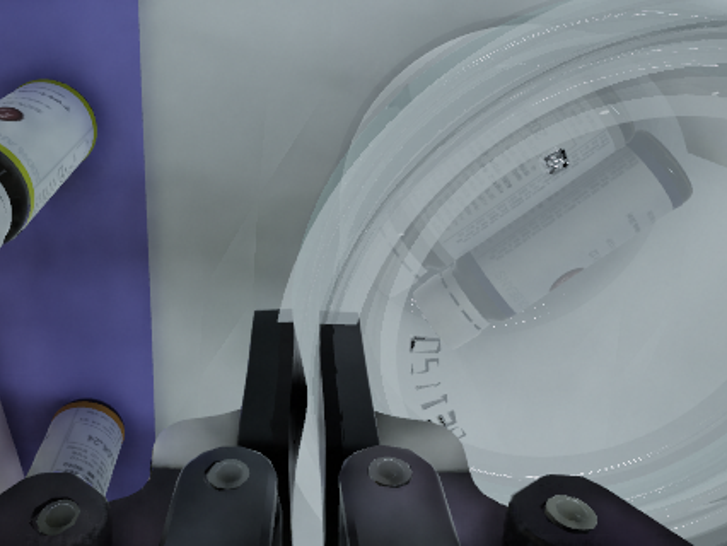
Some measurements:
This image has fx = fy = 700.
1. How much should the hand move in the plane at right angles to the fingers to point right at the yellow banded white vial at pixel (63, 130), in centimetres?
Left by 5.9 centimeters, then up by 2.6 centimeters
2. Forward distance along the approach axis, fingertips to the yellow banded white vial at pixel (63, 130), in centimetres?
5.8 centimeters
